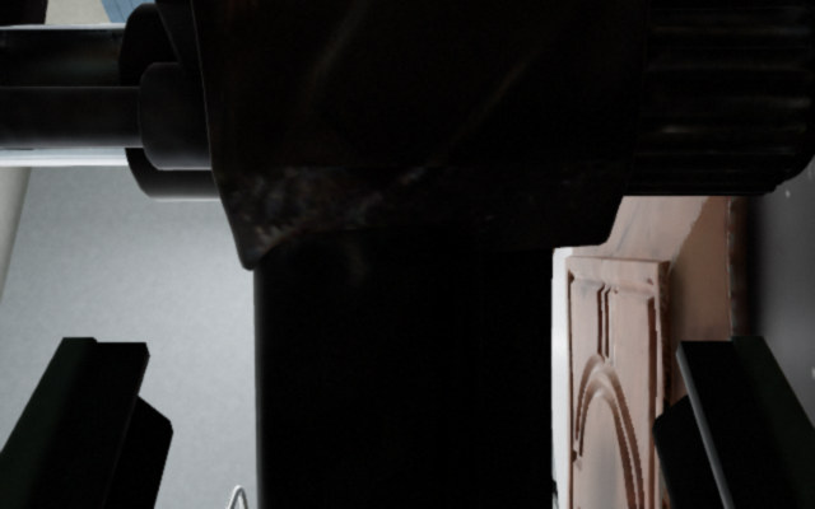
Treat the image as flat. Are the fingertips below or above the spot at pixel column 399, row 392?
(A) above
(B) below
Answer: A
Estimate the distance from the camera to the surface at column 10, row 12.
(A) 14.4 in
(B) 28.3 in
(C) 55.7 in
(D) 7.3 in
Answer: D
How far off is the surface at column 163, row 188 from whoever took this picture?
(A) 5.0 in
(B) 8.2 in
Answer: A
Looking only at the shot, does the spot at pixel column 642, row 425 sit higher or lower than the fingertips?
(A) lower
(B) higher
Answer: A
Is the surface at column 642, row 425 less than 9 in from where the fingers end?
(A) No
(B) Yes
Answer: A
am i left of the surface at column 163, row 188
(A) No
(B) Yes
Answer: A
